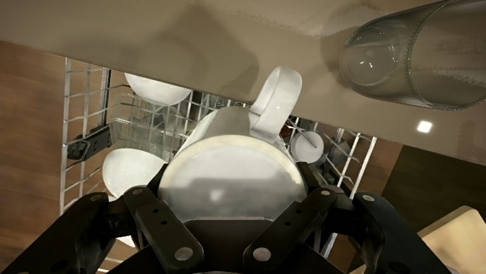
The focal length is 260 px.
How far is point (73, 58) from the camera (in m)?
0.26
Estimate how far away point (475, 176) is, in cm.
131.1
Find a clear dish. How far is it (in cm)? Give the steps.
Location: (135, 124)
Endpoints: (108, 118), (180, 133)
Span in the image = sqrt((180 - 108)^2 + (133 - 118)^2) = 74 px
Actual span: about 14.2 cm
Depth = focal length * actual span / span in the image = 260 * 14.2 / 74 = 49.9 cm
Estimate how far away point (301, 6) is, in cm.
24.8
